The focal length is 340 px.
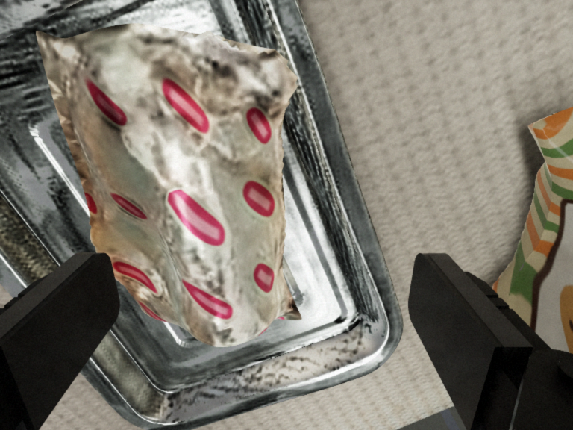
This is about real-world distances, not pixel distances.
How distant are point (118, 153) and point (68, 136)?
0.026 meters

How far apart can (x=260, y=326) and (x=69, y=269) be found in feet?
0.325

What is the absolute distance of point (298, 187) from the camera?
0.180m

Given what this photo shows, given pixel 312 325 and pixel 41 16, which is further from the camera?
pixel 312 325

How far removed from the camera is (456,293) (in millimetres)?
73

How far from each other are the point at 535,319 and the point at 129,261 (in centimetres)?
21.5

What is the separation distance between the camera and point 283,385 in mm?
211

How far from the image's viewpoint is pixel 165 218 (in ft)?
0.426

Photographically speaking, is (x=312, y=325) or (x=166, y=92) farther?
(x=312, y=325)

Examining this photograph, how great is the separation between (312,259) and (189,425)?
13.8cm

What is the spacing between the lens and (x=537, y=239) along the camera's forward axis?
0.183 meters

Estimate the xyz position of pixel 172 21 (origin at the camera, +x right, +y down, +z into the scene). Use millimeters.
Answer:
(-50, -85, 147)

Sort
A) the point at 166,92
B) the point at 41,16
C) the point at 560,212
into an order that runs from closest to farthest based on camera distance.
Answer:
the point at 166,92, the point at 41,16, the point at 560,212

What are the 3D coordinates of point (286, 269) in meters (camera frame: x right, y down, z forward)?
(0.000, 0.032, 0.198)

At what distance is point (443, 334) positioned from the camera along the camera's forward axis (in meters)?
0.077

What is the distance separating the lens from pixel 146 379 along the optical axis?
8.79 inches

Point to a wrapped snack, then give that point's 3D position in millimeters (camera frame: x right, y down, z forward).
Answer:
[186, 148], at (-37, -25, 126)

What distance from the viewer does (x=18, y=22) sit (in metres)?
0.141
